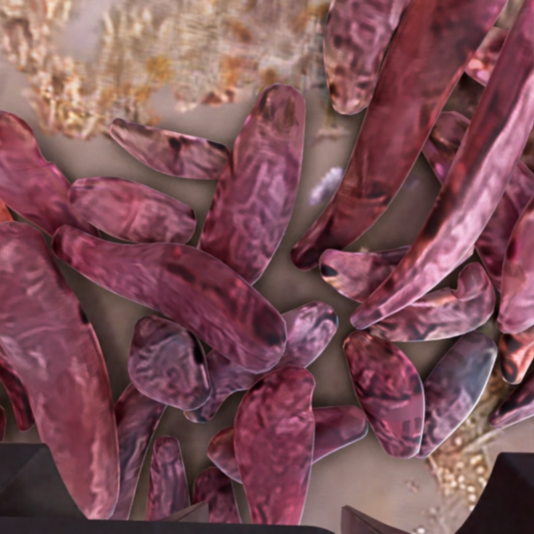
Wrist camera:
how far forward must the claw go to be level with the big chili at pixel (x=54, y=318)
Give it in meters. Round it. Tell me briefly.
Close to 0.03 meters.
How far off are the gripper fingertips from the red chili at pixel (x=269, y=426) in meters? Round it. Tell me briefly.
0.03 meters, roughly.
What's the camera depth reading for the purplish vegetable at pixel (x=365, y=45) in meters? Round it. Tell me briefly.
That's 0.15 meters.
The surface at (x=219, y=318) — how far ahead of the fingertips along the approach axis in meters? Round it. Tell me briefly.
Roughly 0.02 meters.
How much do the fingers need to go left or right to get in line with the big chili at pixel (x=54, y=318) in meters? Round it. Tell me briefly.
0.10 meters to the left, more or less.
What vertical correction in the tool frame aligns the tool tip with the purplish vegetable at pixel (x=365, y=45) in meters? Round it. Tell me briefly.
Should be 0.19 meters up.
Suppose you drive the end effector forward by 0.032 meters. Would you still come up short of the surface at (x=24, y=156)?
Yes
how much left or right till im lined up with the purplish vegetable at pixel (x=365, y=45)
Give it in meters. Round it. Tell me briefly.
For the purplish vegetable at pixel (x=365, y=45): 0.04 meters to the right.
